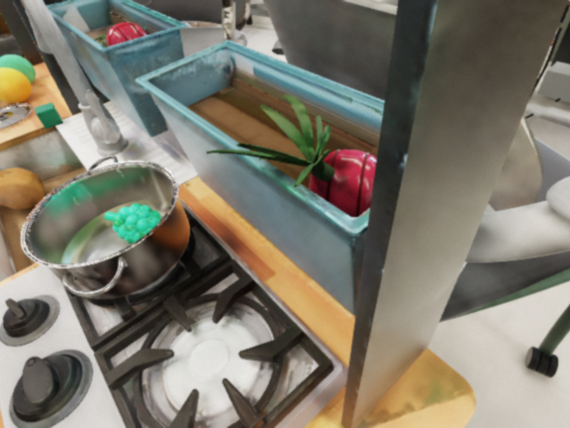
Question: Is the red round vegetable toy at <347, 179> more distant from the camera than 40 cm?
(1) No (2) Yes
Answer: 1

Question: Is the spot at pixel <164, 420> more distant from the camera than 10 cm?
(1) No (2) Yes
Answer: 2

Question: Is the stove knob at <42, 382> more distant from the camera than 20 cm?
(1) Yes (2) No
Answer: 1

Question: Is the spot at pixel <313, 412> more distant from the camera than 10 cm?
(1) No (2) Yes
Answer: 2

Question: Is the spot at pixel <41, 218> more distant from the camera than 20 cm?
(1) No (2) Yes
Answer: 2

Question: Is the spot at pixel <158, 219> more distant from the camera than 60 cm?
(1) Yes (2) No
Answer: 2

Question: Looking at this photo, what's the depth of the spot at pixel <527, 65>?
(1) 11 cm (2) 19 cm
Answer: 1

